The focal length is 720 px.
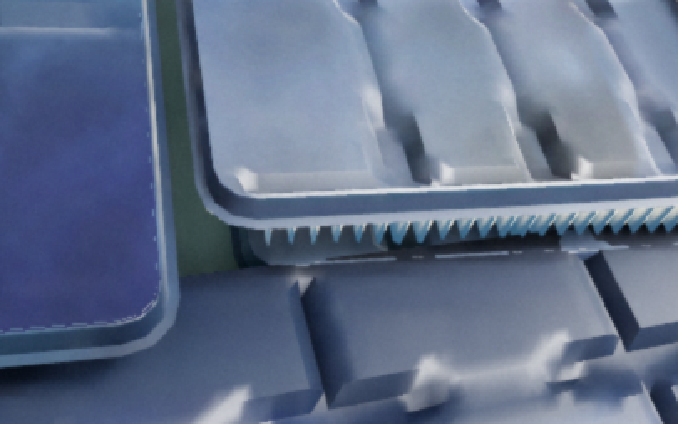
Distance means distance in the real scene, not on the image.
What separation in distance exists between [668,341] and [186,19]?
0.265 metres

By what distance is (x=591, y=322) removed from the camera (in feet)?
1.068

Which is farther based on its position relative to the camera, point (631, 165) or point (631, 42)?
point (631, 42)

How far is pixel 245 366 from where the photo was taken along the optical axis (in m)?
0.283

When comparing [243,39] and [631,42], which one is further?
[631,42]

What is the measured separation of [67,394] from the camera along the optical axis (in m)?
0.264

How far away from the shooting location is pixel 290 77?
0.960 feet

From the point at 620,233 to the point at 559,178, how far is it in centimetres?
8.6

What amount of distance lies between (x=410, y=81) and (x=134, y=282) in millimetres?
140

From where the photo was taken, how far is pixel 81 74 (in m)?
0.291

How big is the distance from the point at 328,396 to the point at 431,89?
0.133 meters

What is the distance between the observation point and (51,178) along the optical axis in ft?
0.852

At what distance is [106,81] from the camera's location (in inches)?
11.49

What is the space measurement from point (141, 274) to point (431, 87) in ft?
0.464

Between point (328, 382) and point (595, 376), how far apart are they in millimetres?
122

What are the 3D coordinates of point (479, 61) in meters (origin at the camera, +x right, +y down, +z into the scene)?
(0.062, -0.066, 0.320)

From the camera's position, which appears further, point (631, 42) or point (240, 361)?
point (631, 42)

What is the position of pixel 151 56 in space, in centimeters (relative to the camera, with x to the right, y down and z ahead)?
(-8.1, -6.7, 31.9)

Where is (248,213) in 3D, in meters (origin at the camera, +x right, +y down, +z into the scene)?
(-0.032, 0.001, 0.260)

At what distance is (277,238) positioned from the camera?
322mm

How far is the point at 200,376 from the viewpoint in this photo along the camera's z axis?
0.277 meters
